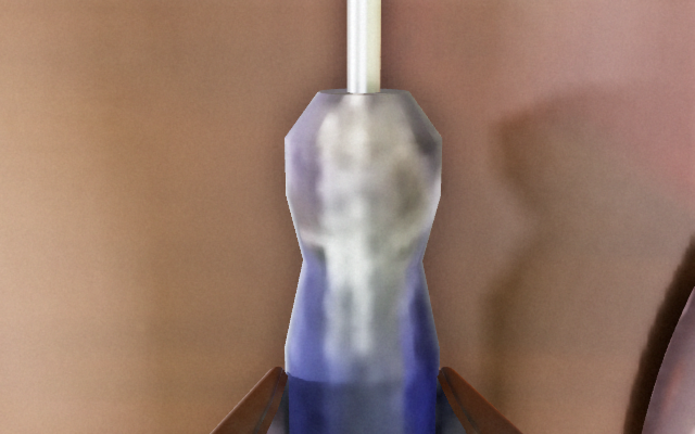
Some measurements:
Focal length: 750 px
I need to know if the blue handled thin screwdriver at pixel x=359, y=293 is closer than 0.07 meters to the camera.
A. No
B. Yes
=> A
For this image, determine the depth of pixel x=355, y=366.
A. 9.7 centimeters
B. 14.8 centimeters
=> A
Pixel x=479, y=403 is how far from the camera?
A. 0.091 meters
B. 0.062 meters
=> A
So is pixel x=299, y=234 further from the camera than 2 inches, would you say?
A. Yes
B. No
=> A
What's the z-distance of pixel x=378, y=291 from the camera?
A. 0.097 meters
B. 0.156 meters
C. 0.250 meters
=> A
